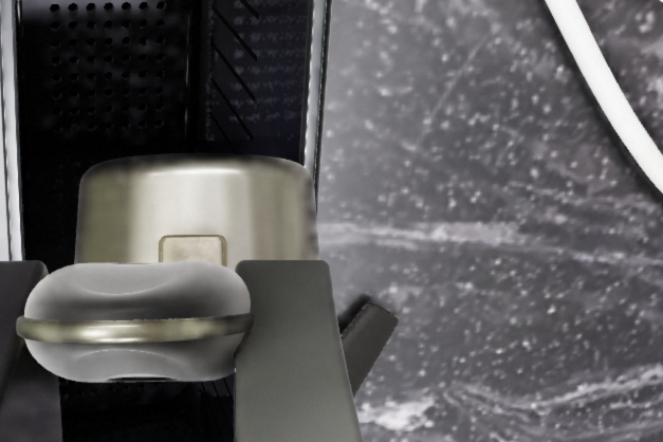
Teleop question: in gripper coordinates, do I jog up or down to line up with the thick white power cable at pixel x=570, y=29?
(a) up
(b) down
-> (b) down
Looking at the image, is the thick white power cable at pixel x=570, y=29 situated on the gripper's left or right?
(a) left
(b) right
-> (b) right
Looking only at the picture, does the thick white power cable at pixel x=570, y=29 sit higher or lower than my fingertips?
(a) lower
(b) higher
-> (b) higher
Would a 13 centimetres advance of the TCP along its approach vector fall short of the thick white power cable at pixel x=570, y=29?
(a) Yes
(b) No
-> (a) Yes
